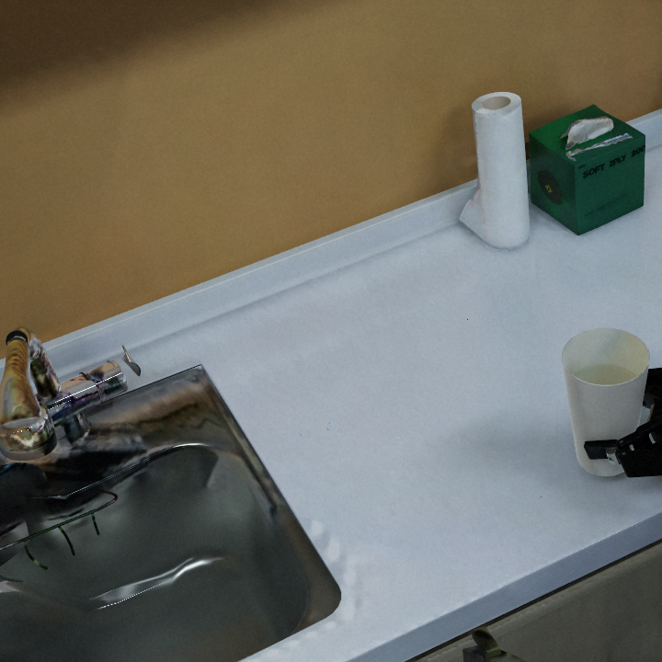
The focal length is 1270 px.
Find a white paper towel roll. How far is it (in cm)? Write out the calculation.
Position in the image: (502, 191)
Opposite edges: (493, 93), (493, 248)
Apparent span = 248 - 93 = 155 px
Actual span: about 21.8 cm
Distance = focal length * actual span / apparent span = 1270 * 21.8 / 155 = 178.6 cm
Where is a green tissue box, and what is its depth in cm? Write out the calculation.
Position in the image: (614, 160)
Opposite edges: (586, 107), (589, 231)
Apparent span = sqrt((589 - 586)^2 + (231 - 107)^2) = 124 px
Actual span: about 17.8 cm
Distance = focal length * actual span / apparent span = 1270 * 17.8 / 124 = 182.3 cm
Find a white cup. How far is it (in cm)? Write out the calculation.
Position in the image: (623, 359)
Opposite edges: (605, 328), (605, 476)
Apparent span = 476 - 328 = 148 px
Actual span: about 16.0 cm
Distance = focal length * actual span / apparent span = 1270 * 16.0 / 148 = 137.3 cm
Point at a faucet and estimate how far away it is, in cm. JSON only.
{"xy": [36, 418], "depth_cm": 125.6}
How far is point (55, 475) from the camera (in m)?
1.545
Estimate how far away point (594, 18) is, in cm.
175.7
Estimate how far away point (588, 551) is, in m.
1.335
